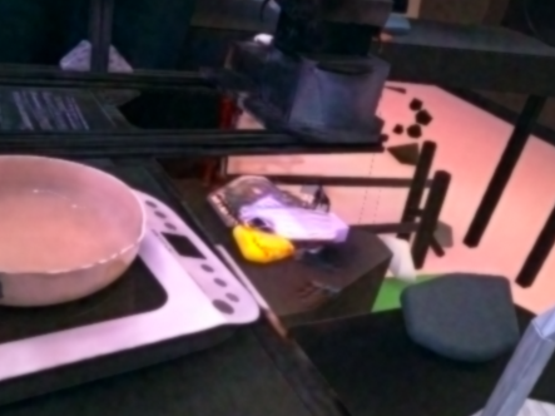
[request] Estimate how far from the lens the toy frying pan at (x=26, y=202) is. Report lengths in centimetres. Return JSON.
[reply] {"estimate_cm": 33.8}
[request] Estimate the camera's range to the surface at (x=487, y=307). Report lengths in centimetres. Return JSON.
[reply] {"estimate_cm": 75.8}
[request] Which lies at the greater depth: the surface at (x=545, y=415) or the surface at (x=362, y=59)? Return JSON.
[reply] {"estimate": "surface at (x=362, y=59)"}
[request] Depth check: which is nearer the camera, the surface at (x=439, y=331) or the surface at (x=168, y=371)? Return JSON.
[reply] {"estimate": "surface at (x=168, y=371)"}
[request] Is the gap between the camera and the surface at (x=159, y=280) smaller than 62 centimetres? Return JSON.
[reply] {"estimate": true}
[request] How far into the scene is the surface at (x=305, y=364), counting from the camera (centimetres)? Return JSON.
[reply] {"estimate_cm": 33.3}
